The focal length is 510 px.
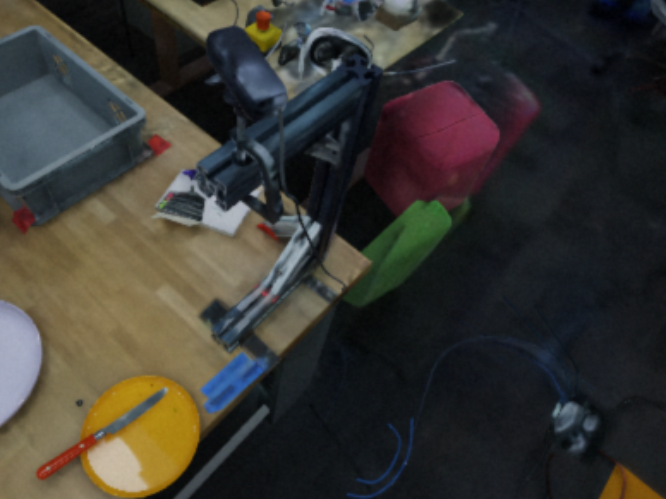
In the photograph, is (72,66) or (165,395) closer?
(165,395)

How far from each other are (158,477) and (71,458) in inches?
5.08

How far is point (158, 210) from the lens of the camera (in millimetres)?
993

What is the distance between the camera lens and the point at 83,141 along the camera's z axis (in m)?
1.063

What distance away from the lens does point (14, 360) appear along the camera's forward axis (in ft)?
2.603

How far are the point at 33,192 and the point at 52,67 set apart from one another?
16.37 inches

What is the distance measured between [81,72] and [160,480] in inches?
32.68

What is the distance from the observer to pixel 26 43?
3.516 feet

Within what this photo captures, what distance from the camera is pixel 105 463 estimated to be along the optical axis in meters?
0.736

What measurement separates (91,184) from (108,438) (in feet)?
1.665

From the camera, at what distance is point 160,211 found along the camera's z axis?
3.267 feet

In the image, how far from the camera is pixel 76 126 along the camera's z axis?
1.084 metres

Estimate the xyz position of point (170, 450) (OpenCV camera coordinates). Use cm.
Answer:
(-25.0, 30.4, 76.1)

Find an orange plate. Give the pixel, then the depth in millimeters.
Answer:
[124, 455], 747 millimeters

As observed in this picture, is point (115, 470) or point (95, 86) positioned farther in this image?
point (95, 86)

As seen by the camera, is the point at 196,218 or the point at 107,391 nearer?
the point at 107,391

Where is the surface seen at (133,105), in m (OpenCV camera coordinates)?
(-0.406, -0.290, 0.984)

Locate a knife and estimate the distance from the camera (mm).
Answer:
[54, 467], 705 mm

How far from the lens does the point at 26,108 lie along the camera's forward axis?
109.0 centimetres
